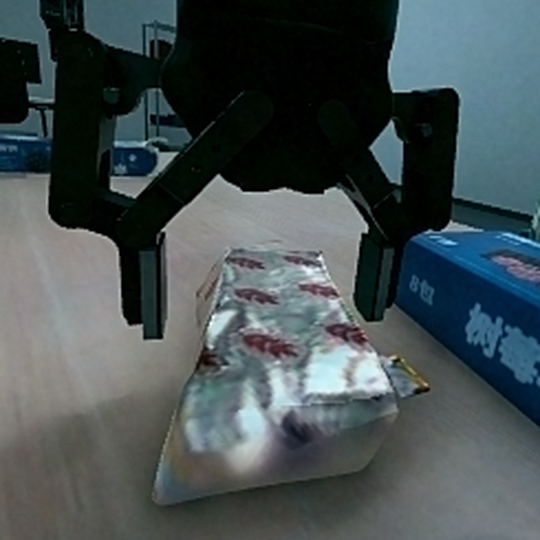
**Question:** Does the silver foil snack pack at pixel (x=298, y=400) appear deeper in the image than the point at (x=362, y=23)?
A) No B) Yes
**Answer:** B) Yes

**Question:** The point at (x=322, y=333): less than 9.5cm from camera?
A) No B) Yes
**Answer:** A) No

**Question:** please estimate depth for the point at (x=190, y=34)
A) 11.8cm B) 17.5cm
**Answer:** A) 11.8cm

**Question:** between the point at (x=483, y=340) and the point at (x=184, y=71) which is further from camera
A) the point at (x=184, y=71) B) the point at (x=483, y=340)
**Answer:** B) the point at (x=483, y=340)

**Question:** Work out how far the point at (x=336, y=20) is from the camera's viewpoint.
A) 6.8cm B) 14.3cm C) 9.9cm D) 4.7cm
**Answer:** C) 9.9cm

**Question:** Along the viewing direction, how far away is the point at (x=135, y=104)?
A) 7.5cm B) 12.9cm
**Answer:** B) 12.9cm

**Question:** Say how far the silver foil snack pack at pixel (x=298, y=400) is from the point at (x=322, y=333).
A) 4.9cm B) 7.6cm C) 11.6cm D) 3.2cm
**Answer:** D) 3.2cm

